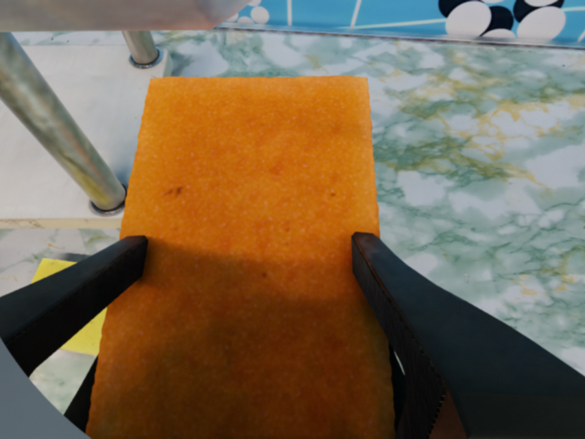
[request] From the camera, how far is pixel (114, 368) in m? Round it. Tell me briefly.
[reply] 0.09 meters or so.
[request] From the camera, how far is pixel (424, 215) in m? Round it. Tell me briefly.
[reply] 0.39 meters or so.
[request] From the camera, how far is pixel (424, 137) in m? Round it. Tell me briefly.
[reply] 0.43 meters or so.
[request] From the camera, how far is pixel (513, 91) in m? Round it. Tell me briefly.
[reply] 0.46 meters or so.
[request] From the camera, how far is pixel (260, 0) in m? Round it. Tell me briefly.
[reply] 0.53 meters or so.
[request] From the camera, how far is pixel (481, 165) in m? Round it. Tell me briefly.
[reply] 0.41 meters or so.
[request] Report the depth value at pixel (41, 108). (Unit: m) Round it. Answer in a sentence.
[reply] It's about 0.23 meters away.
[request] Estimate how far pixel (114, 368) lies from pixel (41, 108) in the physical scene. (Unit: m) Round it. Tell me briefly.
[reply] Straight line: 0.19 meters.
